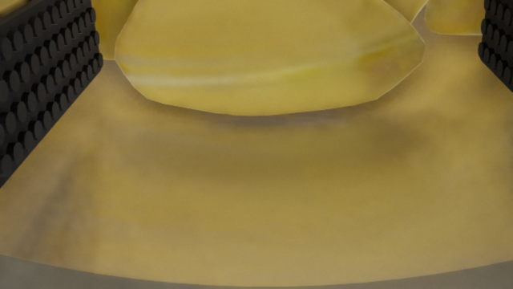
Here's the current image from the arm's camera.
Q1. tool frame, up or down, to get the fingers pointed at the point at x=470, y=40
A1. down

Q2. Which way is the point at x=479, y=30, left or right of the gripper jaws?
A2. right

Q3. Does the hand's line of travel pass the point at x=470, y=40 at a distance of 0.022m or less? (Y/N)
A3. N

